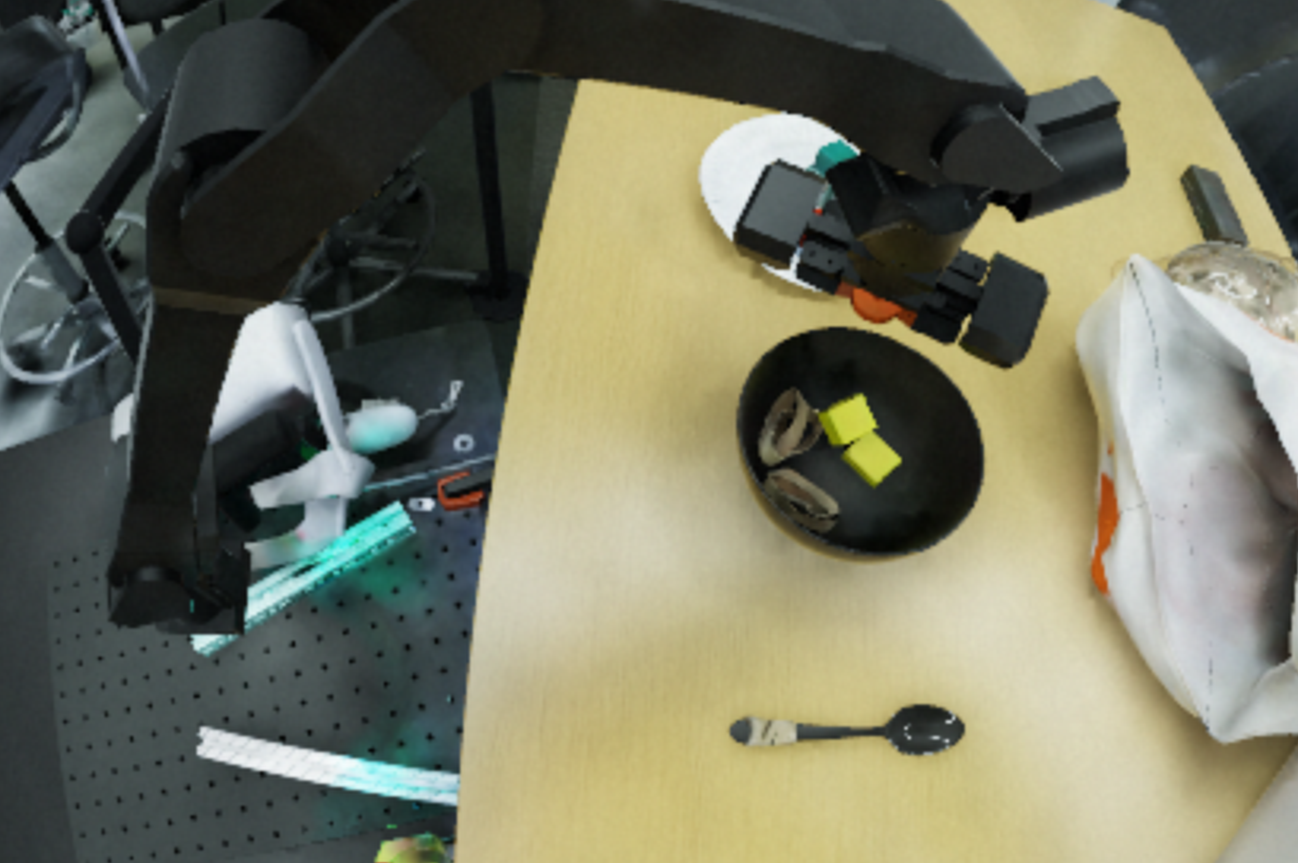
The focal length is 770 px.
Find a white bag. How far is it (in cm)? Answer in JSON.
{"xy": [1223, 442], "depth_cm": 62.4}
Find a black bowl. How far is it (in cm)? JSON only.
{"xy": [883, 521], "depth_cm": 54.2}
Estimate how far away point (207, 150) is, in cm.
15.7
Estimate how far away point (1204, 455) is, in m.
0.615
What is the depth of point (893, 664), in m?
0.503
